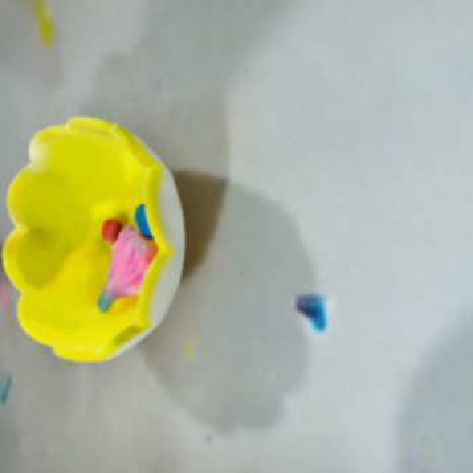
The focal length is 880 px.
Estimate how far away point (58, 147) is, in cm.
21.7
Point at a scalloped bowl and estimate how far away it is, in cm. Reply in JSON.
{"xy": [60, 235], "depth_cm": 22.7}
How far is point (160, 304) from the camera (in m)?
0.195
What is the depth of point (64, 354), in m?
0.204
